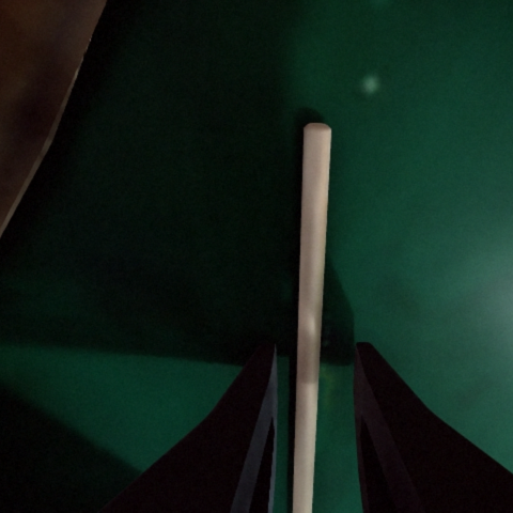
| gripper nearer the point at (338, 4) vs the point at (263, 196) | The point at (263, 196). |
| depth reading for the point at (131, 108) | 9.7 centimeters. |
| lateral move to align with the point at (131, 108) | Left: 3.1 centimeters. |
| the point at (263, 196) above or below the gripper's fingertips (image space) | Above. |
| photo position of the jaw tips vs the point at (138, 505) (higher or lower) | Higher. |
